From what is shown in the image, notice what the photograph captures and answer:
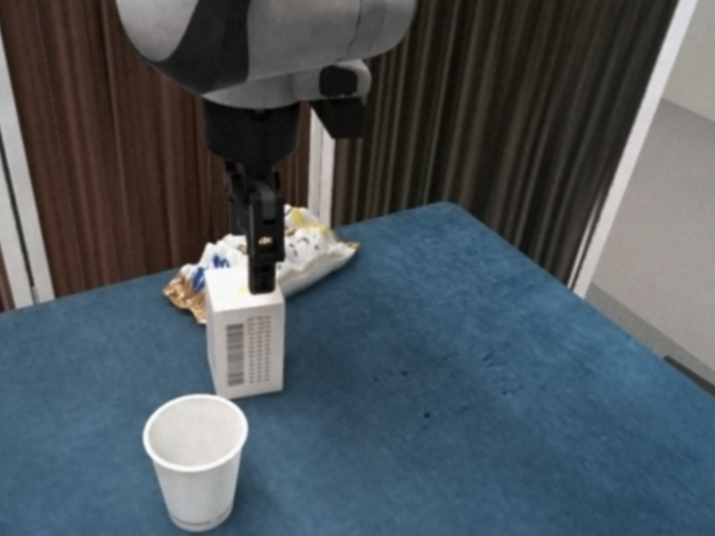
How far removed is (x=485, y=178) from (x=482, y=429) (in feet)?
2.306

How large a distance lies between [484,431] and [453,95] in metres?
0.721

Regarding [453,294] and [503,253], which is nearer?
[453,294]

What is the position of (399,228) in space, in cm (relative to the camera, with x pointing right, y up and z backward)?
(5.8, 5.3, -97.9)

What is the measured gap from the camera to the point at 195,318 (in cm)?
79.1

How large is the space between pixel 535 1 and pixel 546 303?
53.1cm

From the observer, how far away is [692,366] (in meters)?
1.954

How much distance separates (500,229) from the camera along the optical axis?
1359mm

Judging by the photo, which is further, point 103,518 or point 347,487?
point 347,487

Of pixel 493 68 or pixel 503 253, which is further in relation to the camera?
pixel 493 68

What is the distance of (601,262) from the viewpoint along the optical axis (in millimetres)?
2351

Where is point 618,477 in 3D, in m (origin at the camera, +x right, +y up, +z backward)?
(0.240, -0.192, -0.654)

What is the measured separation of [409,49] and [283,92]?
2.485 ft

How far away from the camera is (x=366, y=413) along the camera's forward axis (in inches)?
27.39

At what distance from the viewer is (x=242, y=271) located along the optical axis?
0.681 meters

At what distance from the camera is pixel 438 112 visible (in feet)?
4.188

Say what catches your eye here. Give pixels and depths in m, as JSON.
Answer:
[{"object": "white paper cup", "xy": [185, 454], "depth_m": 0.599}, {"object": "white box", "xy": [248, 327], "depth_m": 0.652}]

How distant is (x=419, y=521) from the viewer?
60.0 centimetres
